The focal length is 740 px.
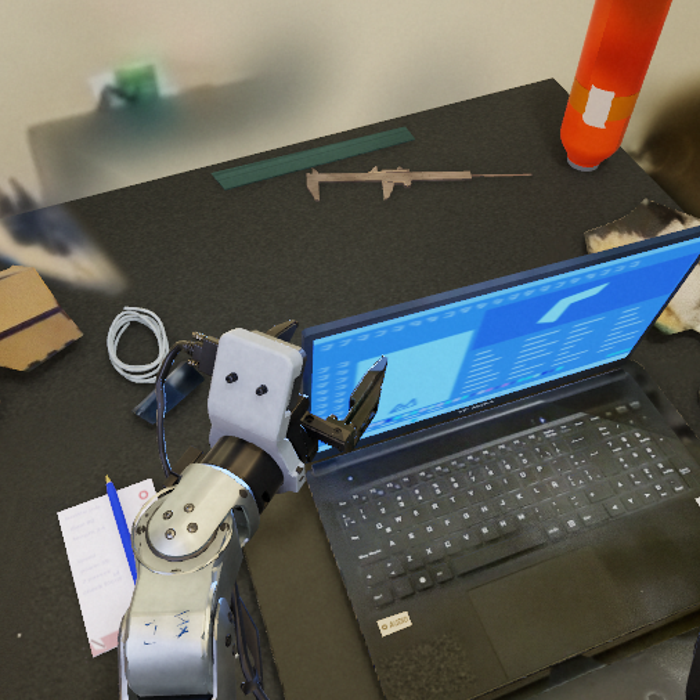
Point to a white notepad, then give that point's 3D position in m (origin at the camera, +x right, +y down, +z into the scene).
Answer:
(89, 559), at (-0.230, 0.184, 0.665)

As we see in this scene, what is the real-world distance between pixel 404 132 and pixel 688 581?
2.350 ft

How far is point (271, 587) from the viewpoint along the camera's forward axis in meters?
0.635

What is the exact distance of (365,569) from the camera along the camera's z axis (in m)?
0.630

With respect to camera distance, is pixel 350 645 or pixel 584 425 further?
pixel 584 425

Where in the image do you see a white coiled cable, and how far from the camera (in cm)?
[115,363], 77.7 cm

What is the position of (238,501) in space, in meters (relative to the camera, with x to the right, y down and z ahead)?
(-0.063, 0.086, 0.427)

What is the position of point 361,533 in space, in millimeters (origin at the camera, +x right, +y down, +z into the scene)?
(11, 159, 650)

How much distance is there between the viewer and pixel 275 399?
0.420m

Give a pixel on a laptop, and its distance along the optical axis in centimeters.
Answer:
(552,538), 64.9 centimeters

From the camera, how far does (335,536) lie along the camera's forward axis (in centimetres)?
64.8

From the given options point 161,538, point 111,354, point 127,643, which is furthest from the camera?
point 111,354

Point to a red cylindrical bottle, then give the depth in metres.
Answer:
(608, 107), 0.925 metres

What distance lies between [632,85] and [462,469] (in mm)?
551

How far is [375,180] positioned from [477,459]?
18.22 inches

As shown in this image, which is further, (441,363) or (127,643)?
(441,363)

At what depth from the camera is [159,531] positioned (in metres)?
0.411

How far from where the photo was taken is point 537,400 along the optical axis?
73.3 cm

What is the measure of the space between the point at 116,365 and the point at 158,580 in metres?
0.427

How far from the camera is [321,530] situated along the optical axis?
668 millimetres

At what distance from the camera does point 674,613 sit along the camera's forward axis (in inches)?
24.07
